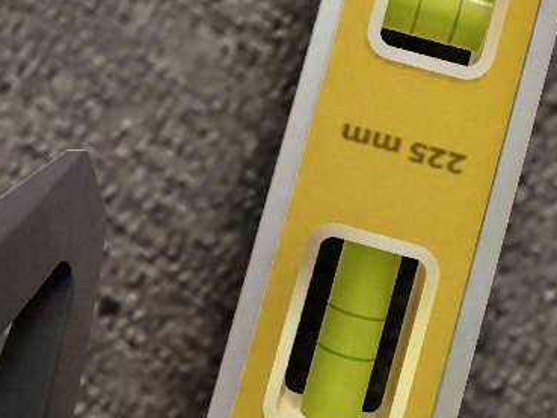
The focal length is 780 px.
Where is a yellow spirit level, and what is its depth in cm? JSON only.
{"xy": [378, 126], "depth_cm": 12.9}
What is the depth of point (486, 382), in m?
0.142
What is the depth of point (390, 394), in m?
0.132
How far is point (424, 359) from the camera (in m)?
0.127
